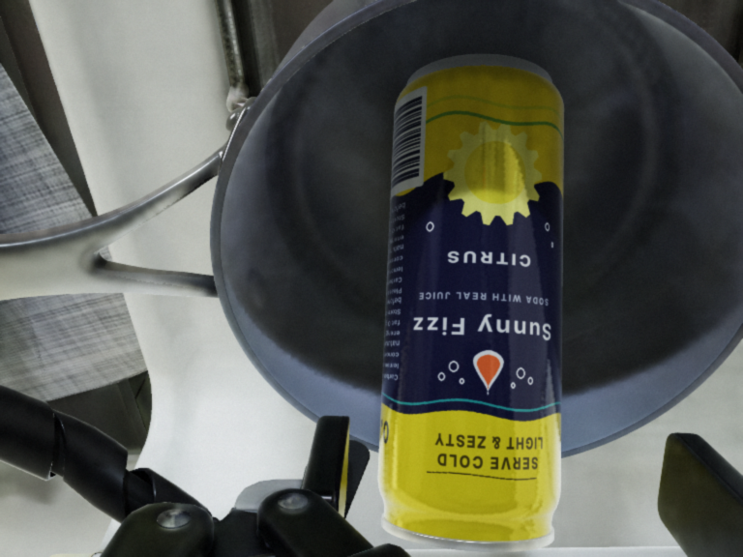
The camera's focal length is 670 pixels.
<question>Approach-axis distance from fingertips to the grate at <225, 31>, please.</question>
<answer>Estimated 13.7 cm.</answer>
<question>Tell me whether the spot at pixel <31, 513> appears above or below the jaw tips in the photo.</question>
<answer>The spot at pixel <31, 513> appears below the jaw tips in the photo.</answer>
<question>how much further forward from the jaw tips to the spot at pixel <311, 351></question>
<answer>Approximately 8.7 cm.</answer>
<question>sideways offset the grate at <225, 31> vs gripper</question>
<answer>Best guess: 9.3 cm to the left.</answer>
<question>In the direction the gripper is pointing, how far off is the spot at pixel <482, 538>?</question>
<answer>Around 1.2 cm forward.</answer>
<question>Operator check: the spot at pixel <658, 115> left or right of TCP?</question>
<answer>The answer is right.</answer>
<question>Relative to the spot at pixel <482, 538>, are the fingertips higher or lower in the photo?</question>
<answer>In the photo, the fingertips appear higher than the spot at pixel <482, 538>.</answer>
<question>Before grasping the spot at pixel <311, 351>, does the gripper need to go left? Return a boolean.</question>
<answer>true</answer>
